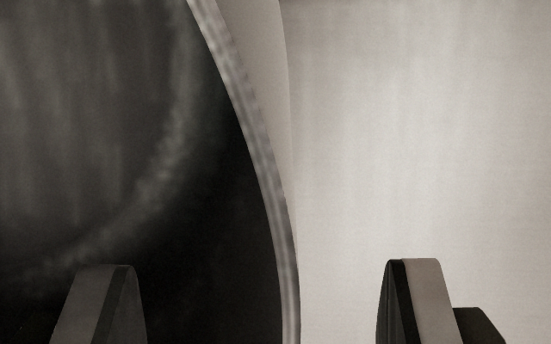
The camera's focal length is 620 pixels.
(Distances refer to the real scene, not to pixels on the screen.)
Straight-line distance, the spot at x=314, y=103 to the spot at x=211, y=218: 4.6 cm.
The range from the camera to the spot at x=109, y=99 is 17.7 cm.
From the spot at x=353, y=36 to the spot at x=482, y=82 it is 4.0 cm.
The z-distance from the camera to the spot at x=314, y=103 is 17.9 cm.
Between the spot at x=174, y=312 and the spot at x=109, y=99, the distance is 6.7 cm.
